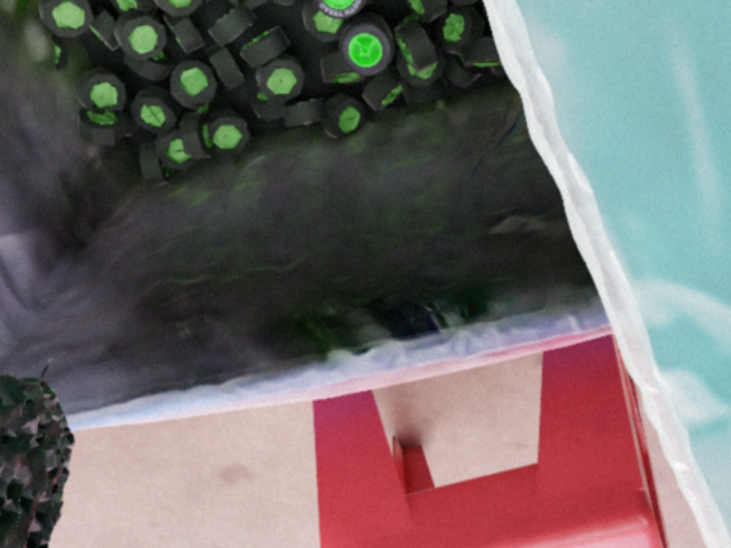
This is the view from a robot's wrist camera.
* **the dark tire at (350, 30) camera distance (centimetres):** 69.4
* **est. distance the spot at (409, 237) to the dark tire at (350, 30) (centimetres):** 21.7
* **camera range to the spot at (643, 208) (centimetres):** 15.6
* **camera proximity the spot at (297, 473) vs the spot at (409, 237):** spot at (409, 237)
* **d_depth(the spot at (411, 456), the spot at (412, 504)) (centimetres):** 49.1
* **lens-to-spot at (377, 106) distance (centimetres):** 78.9
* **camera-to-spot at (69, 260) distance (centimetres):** 72.4
